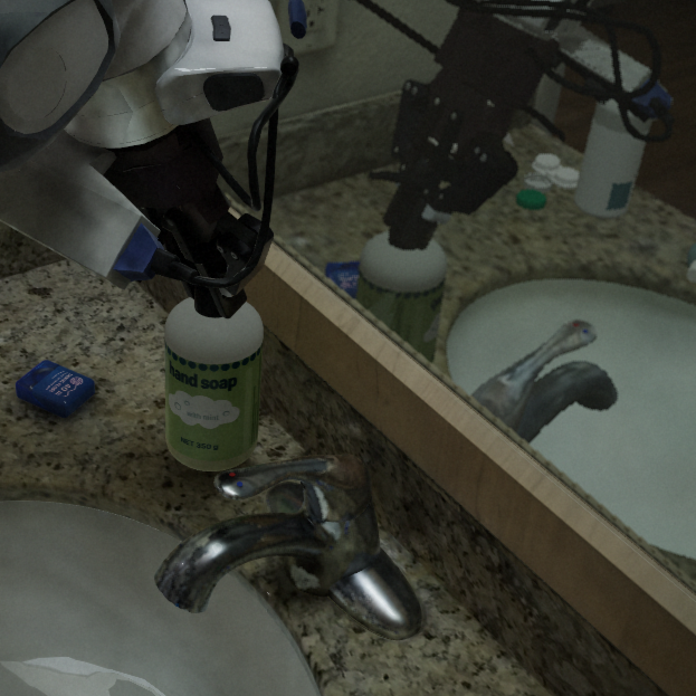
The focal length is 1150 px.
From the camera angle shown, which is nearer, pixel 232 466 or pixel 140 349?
pixel 232 466

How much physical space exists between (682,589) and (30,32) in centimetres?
42.8

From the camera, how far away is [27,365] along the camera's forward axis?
3.108ft

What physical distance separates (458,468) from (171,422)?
0.703 feet

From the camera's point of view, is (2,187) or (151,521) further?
(151,521)

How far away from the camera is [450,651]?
2.463ft

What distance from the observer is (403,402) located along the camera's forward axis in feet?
2.492

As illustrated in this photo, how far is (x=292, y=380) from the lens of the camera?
87.6 centimetres

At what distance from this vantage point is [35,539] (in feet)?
2.900

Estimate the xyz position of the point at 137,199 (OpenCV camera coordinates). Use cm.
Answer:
(-11.9, -8.4, 65.5)

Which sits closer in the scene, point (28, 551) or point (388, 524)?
point (388, 524)

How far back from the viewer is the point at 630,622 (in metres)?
0.645

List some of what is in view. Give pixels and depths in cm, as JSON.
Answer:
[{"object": "green soap pump bottle", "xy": [210, 415], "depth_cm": 79.5}, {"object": "chrome faucet", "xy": [366, 580], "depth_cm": 76.9}, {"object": "blue container", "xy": [64, 396], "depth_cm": 89.4}]

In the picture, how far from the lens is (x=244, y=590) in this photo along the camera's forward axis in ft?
2.713

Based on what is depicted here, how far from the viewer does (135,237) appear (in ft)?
1.874

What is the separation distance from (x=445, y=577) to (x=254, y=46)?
38.3cm

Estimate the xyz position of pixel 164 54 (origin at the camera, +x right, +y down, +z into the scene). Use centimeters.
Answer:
(-9.2, -14.8, 58.0)

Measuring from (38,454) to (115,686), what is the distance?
0.619 ft
